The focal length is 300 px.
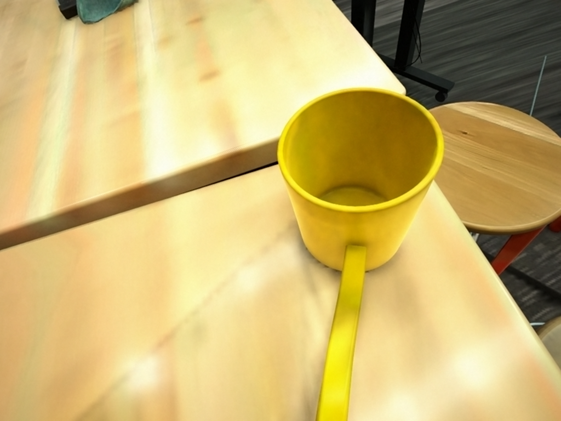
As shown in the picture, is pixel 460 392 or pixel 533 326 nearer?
pixel 460 392

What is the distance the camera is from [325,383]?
0.133m

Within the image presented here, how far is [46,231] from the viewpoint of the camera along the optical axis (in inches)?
12.86

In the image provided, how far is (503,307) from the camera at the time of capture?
20.2 centimetres

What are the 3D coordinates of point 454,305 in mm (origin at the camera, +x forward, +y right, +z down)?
(207, 119, 65)

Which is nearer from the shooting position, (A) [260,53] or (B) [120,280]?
(B) [120,280]

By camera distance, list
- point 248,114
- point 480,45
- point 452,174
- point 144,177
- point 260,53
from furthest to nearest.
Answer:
point 480,45
point 452,174
point 260,53
point 248,114
point 144,177

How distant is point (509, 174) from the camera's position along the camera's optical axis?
58.6 centimetres

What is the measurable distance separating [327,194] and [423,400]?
0.527 ft

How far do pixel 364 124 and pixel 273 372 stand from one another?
0.179 m

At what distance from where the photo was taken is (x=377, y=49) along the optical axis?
1884 millimetres

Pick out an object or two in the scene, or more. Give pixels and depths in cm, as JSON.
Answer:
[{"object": "yellow mug", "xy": [384, 165], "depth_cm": 22.5}]

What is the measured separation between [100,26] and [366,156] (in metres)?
0.518

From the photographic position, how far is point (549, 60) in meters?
1.589

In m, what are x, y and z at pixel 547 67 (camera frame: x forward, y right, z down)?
(1.569, 1.388, -0.746)

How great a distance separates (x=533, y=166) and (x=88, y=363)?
76.0cm

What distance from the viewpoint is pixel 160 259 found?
0.261 m

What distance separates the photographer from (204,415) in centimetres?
19.8
